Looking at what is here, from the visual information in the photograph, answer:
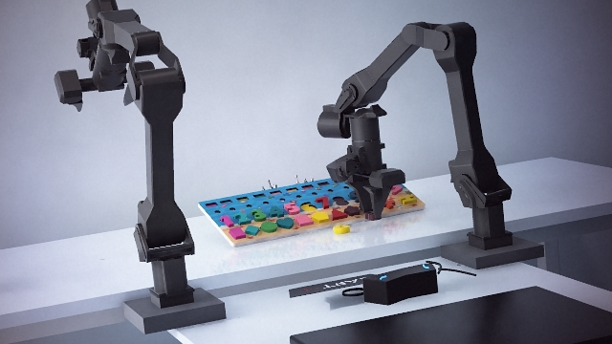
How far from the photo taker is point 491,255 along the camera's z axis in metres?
2.40

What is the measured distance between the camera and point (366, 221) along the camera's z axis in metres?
2.72

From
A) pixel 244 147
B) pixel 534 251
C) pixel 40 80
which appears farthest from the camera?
pixel 244 147

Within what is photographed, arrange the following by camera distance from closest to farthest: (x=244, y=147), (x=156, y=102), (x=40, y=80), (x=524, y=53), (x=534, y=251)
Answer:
1. (x=156, y=102)
2. (x=534, y=251)
3. (x=40, y=80)
4. (x=244, y=147)
5. (x=524, y=53)

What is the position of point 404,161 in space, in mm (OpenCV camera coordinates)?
(235, -24, 3203)

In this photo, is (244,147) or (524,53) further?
(524,53)

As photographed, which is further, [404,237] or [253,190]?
[253,190]

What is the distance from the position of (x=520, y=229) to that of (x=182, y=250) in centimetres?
70.9

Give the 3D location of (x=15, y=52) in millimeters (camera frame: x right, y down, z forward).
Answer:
(-615, -254, 2837)

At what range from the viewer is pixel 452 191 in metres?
2.96

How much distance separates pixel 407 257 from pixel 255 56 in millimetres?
710

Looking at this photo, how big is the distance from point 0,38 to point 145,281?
0.74m

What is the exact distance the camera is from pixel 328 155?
3.13 metres

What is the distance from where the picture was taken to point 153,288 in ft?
7.46

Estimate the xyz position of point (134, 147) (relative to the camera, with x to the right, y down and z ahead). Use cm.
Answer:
(-37.9, -5.4, 295.4)

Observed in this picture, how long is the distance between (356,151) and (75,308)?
65.5cm

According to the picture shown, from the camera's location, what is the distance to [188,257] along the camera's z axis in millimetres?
2546

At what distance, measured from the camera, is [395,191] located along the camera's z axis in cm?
280.4

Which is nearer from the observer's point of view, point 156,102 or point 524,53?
point 156,102

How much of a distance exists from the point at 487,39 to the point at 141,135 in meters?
0.89

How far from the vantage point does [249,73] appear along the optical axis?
3035 millimetres

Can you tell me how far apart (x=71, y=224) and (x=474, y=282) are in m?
1.01

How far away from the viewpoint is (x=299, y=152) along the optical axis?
122.08 inches
